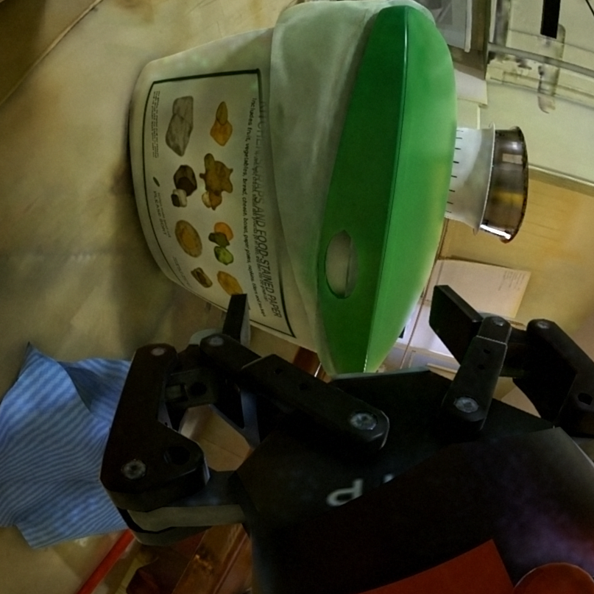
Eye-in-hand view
additional distance the glass panel @ <496, 62> beyond the red long stick @ <118, 550>: 0.558 m
the white container @ <289, 180> observed depth: 0.182 m
the spot at <103, 259> distance from viewpoint: 0.263 m
the spot at <233, 391> distance from viewpoint: 0.118 m
camera-nearest of the spot at <315, 355> and the spot at <393, 409>: The spot at <393, 409>
farther target (the spot at <301, 78>, the spot at <206, 143>): The spot at <206, 143>
the spot at <103, 259> / the red long stick @ <118, 550> distance: 0.372 m
